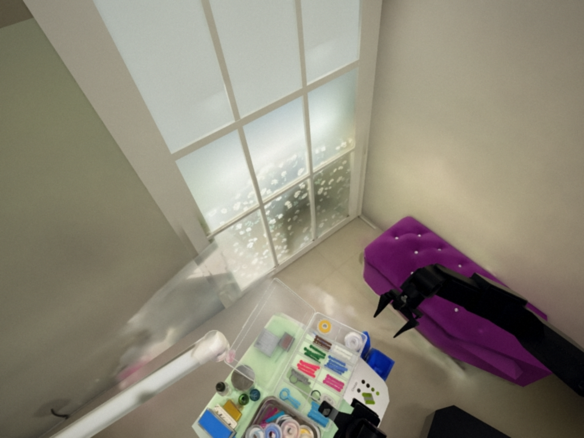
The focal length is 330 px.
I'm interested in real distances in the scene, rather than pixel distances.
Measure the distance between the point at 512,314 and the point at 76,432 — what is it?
1326 millimetres

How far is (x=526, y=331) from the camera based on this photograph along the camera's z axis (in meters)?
0.909

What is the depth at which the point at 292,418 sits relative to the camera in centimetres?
94.2

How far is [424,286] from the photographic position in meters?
0.886

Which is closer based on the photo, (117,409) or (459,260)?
(117,409)

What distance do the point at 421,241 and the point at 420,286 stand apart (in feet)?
3.642

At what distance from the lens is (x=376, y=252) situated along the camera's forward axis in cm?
192.7

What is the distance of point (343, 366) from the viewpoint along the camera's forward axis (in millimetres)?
1021

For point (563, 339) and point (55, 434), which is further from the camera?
point (55, 434)

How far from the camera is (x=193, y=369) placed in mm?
1048

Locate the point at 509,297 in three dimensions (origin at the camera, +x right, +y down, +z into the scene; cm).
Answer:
(62.5, 22.6, 93.6)

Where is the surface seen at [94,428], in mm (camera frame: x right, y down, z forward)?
(-587, 621, 966)

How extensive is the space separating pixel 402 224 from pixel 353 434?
149.4cm

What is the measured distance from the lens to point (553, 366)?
30.87 inches

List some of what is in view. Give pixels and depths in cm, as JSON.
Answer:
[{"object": "steel tray", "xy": [300, 418], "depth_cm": 93.0}, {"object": "clear plastic storage box", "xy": [271, 335], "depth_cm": 100.3}, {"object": "blue topped box", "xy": [220, 426], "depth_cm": 85.9}]

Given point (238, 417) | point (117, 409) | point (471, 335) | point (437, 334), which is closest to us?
point (238, 417)

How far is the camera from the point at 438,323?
1.647 meters

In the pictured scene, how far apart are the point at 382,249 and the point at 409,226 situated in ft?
0.792
